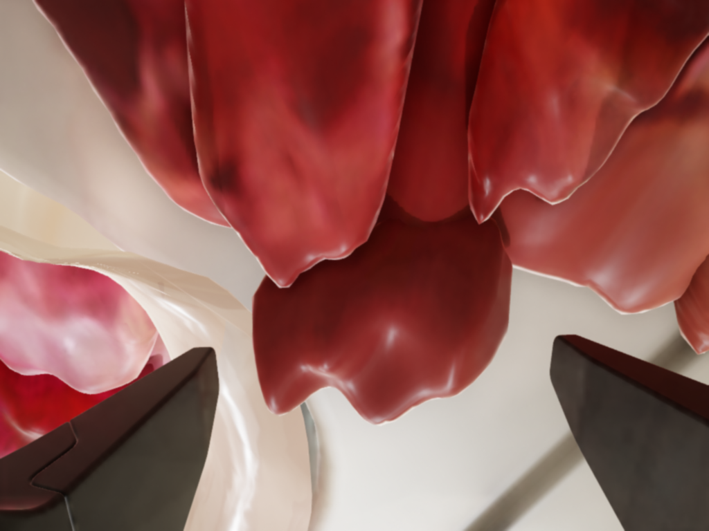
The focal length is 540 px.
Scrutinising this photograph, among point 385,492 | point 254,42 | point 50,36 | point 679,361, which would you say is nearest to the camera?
point 254,42

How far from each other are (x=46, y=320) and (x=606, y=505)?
214 mm

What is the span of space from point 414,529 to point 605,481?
0.138 m

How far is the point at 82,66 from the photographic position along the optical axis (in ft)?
0.384

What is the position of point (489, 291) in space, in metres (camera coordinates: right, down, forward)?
(0.029, 0.006, 0.117)

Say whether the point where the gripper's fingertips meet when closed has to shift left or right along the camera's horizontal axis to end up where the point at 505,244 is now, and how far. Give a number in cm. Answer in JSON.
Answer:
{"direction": "right", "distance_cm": 3.1}

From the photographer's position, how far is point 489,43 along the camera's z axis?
0.104m

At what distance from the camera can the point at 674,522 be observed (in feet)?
0.253

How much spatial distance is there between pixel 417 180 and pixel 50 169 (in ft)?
0.368

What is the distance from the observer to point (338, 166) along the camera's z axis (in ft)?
0.347

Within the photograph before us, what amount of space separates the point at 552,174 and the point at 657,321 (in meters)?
0.109

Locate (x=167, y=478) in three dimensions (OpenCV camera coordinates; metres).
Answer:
(-0.029, 0.033, 0.082)

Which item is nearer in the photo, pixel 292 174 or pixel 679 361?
pixel 292 174

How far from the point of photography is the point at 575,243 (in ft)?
0.447

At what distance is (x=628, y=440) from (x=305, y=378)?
64 mm

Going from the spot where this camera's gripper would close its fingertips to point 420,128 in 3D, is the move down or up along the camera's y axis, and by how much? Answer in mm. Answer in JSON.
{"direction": "up", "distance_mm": 51}

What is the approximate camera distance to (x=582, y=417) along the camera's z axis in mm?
98

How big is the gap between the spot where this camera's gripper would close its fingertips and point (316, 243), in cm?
2.9

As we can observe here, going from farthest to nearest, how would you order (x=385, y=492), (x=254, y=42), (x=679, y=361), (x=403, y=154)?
(x=385, y=492), (x=679, y=361), (x=403, y=154), (x=254, y=42)

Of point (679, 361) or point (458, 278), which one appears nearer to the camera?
point (458, 278)

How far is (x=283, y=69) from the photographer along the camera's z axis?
0.098 metres

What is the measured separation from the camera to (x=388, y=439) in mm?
197

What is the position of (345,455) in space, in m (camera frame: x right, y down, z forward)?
(-0.003, 0.071, 0.199)

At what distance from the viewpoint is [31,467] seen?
0.204ft

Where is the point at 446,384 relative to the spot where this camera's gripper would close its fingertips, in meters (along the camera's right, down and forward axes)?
(0.014, 0.006, 0.007)

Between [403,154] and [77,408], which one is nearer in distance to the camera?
[403,154]

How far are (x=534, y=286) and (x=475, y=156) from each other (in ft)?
0.285
